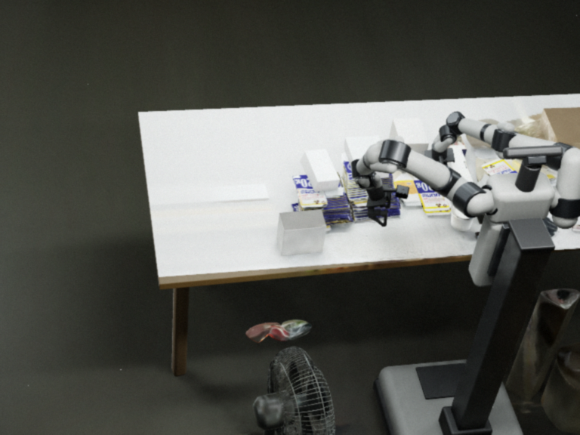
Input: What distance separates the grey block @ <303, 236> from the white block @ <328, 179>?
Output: 0.25 m
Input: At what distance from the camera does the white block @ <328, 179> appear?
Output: 3.77 m
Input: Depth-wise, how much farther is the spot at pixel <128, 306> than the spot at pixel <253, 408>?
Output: 0.76 m
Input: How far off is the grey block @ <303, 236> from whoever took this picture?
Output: 3.64 m
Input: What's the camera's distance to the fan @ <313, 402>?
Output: 3.62 m
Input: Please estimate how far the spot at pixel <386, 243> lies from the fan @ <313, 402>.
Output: 0.62 m
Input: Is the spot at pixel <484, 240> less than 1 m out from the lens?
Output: no
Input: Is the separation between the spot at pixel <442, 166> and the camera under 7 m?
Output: yes
